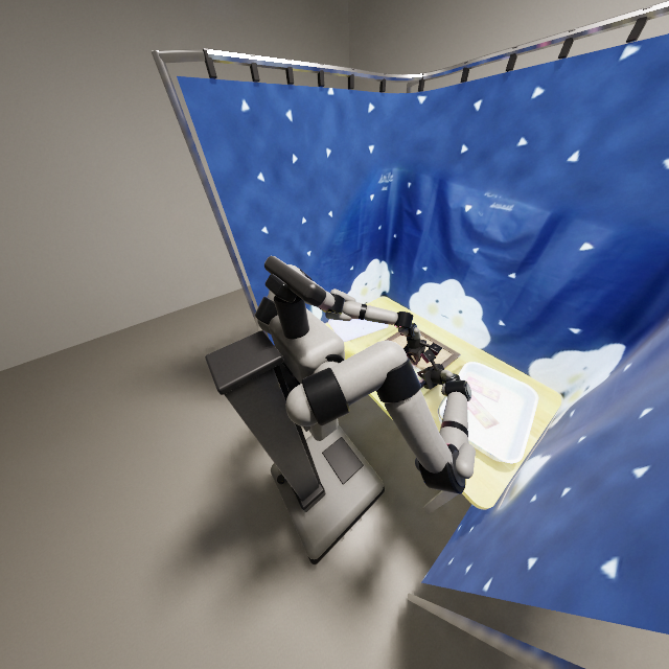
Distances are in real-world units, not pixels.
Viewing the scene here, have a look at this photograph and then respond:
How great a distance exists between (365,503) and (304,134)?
5.191ft

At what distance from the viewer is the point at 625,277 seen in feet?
2.012

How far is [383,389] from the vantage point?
400 mm

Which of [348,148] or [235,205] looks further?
[348,148]

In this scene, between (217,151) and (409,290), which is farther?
(409,290)

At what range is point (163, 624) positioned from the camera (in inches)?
36.31

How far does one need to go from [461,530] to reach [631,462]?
0.669 metres

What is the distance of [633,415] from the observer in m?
0.380

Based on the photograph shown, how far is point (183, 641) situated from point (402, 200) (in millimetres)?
2249

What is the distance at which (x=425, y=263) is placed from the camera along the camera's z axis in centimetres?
113.5

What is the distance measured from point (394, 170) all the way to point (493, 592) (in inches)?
54.65

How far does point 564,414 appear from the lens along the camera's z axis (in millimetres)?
707

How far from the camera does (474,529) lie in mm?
650

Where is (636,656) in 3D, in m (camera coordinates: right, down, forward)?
(1.168, 1.249, 0.810)

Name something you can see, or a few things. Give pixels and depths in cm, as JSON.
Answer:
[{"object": "white tray", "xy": [512, 405], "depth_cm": 81.8}]

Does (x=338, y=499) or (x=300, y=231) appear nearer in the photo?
(x=300, y=231)

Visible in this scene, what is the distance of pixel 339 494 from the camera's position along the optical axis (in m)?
1.077

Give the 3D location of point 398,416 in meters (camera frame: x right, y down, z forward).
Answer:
(0.123, 0.157, 0.401)
